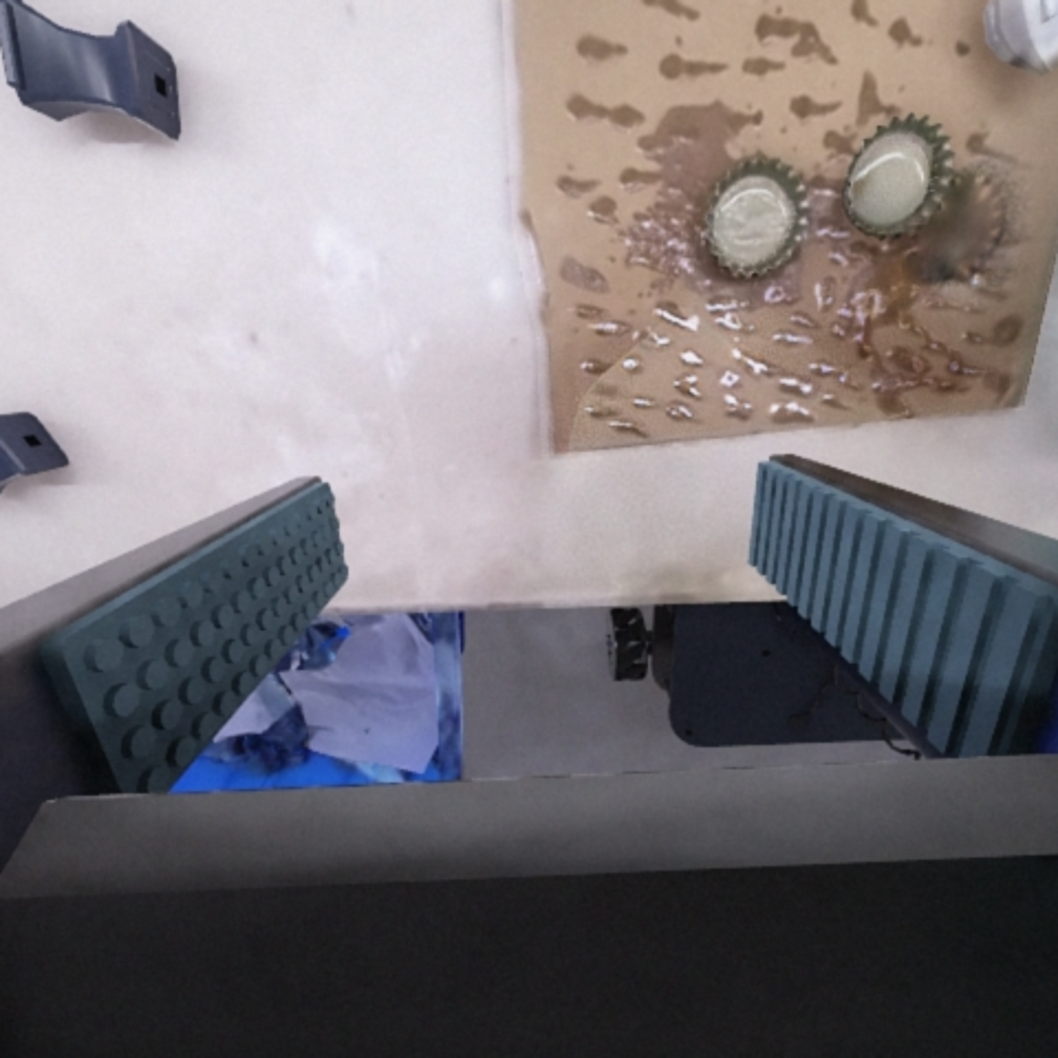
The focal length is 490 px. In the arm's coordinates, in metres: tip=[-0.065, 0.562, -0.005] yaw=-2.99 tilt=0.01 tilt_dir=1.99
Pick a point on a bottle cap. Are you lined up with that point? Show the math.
Bottle cap: pixel (743, 208)
Where the gripper would land: (542, 449)
Error right in the picture ≈ 0.065 m
Error up in the picture ≈ 0.071 m
Picture right, in the arm's axes = (cos(yaw), sin(yaw)) = (cos(-2.99), sin(-2.99)) = (-0.989, -0.151)
Picture up, in the arm's axes = (-sin(yaw), cos(yaw)) = (0.151, -0.989)
Move = error right * picture right + error up * picture up = 0.065 * (-0.989, -0.151) + 0.071 * (0.151, -0.989) = (-0.054, -0.080) m
Goal = tip + move = (-0.065, 0.562) + (-0.054, -0.080) = (-0.119, 0.482) m
Distance to move = sqrt((-0.054)^2 + (-0.080)^2) = 0.097 m
Lined up (within 0.02 m)? 0.097 >= 0.02, so no
